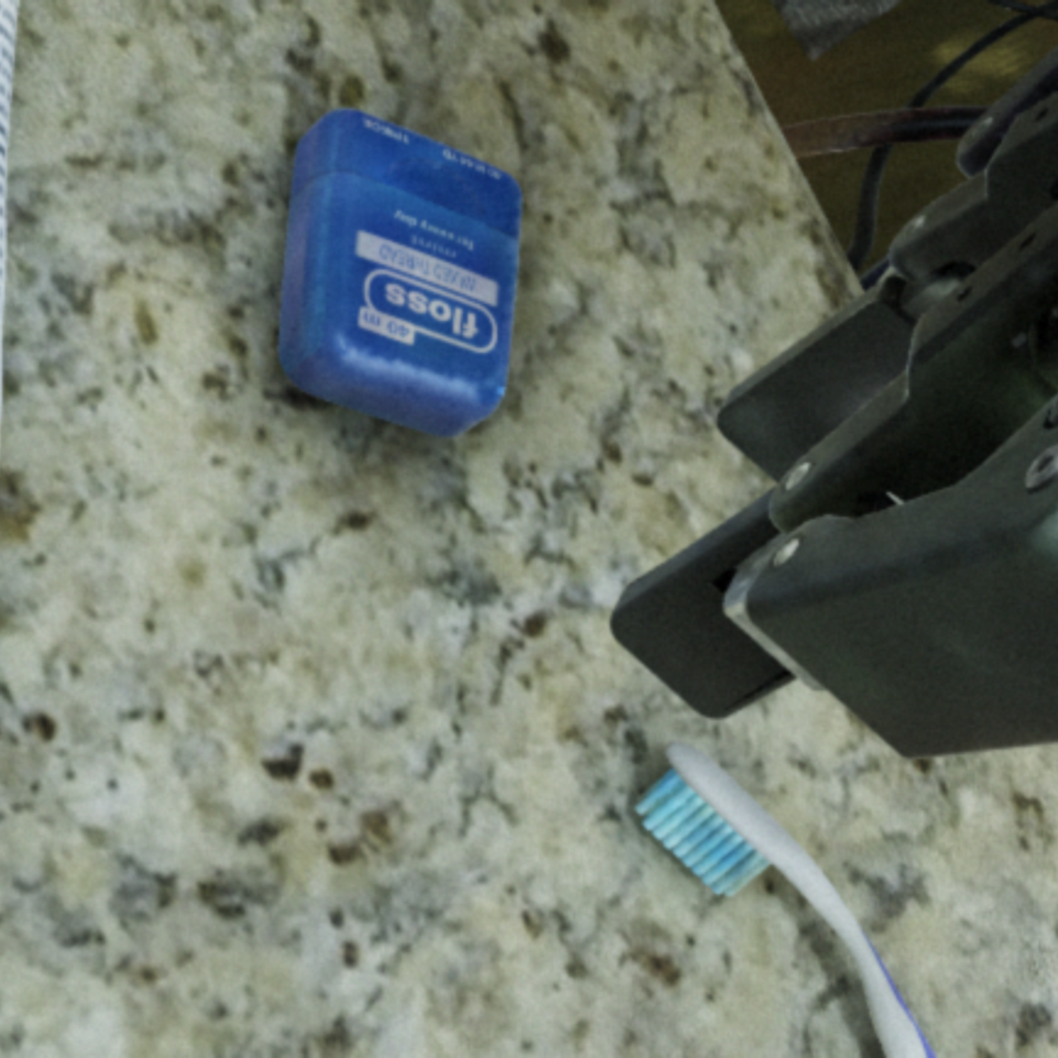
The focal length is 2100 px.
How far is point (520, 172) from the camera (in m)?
0.408
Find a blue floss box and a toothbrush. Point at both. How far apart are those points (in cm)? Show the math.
Blue floss box: at (368, 307), depth ≈ 35.4 cm
Toothbrush: at (740, 831), depth ≈ 36.5 cm
Difference across the image ≈ 11.0 cm
Depth difference = 36.5 − 35.4 = 1.1 cm
Distance = √(difference across the image² + depth difference²) = √(11.0² + 1.1²) = 11.1 cm
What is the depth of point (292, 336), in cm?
35.5
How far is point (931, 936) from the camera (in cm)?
40.6
